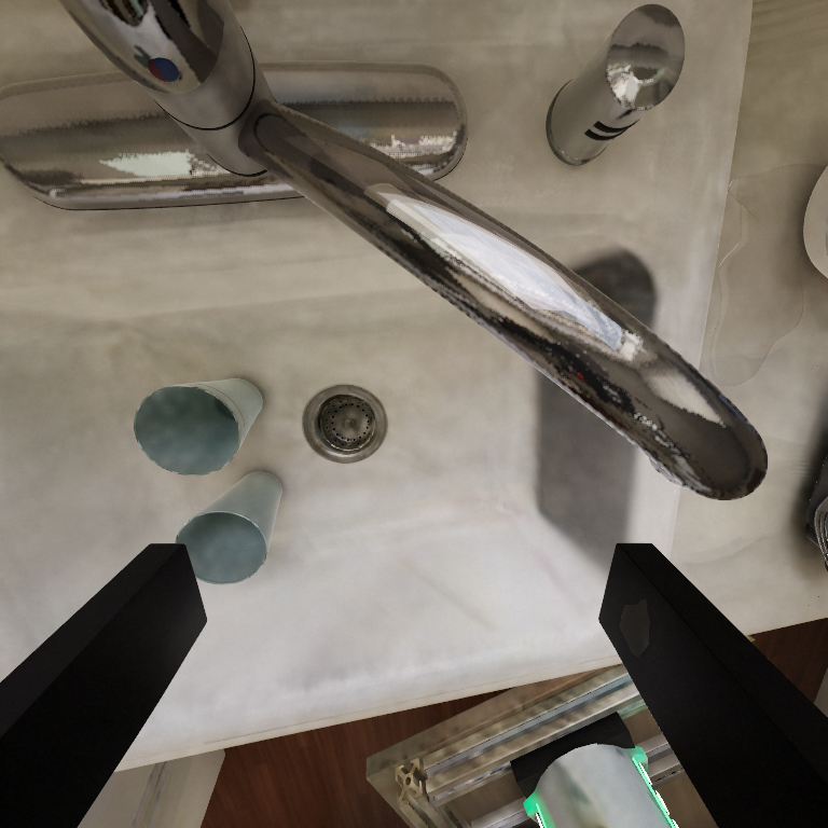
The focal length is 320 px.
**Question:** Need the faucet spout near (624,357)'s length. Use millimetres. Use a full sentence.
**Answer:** In real life, the faucet spout near (624,357) is about 228 millimetres long.

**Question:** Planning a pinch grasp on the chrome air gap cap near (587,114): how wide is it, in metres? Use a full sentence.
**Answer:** The chrome air gap cap near (587,114) is roughly 0.041 metres across.

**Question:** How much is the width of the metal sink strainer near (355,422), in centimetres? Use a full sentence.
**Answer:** For the metal sink strainer near (355,422), the width is 7.8 centimetres.

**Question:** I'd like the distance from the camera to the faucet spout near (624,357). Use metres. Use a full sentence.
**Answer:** The faucet spout near (624,357) appears at a camera distance of 0.090 metres.

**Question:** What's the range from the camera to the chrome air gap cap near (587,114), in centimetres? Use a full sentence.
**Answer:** The range from the camera to the chrome air gap cap near (587,114) is 17.1 centimetres.

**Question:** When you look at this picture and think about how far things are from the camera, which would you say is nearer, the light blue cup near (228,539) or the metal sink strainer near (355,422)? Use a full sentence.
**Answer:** Comparing the light blue cup near (228,539) and the metal sink strainer near (355,422), the smaller distance from the camera belongs to the light blue cup.

